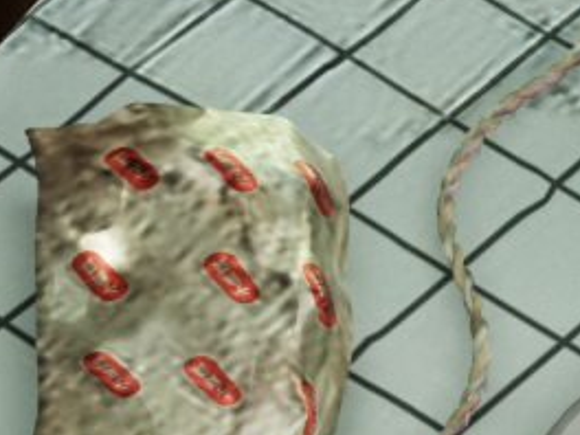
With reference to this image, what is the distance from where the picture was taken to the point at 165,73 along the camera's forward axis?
129.2 cm

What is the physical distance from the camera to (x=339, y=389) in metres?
1.192

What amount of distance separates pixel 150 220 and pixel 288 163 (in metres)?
0.044

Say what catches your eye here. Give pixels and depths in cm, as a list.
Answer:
- silver package (172,385): 116.2 cm

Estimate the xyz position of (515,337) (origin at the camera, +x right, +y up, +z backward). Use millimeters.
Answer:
(58, -31, -1229)

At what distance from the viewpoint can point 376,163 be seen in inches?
50.11

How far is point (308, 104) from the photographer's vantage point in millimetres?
1287

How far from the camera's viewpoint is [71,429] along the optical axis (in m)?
1.147

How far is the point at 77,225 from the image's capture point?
119.8 cm

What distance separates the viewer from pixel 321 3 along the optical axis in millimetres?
1317

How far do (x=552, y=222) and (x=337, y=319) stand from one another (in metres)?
0.089

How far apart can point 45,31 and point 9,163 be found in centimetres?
5.2

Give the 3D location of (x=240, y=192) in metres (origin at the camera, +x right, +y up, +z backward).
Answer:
(-0.012, 0.006, -1.205)

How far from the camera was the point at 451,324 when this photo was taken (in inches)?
48.50
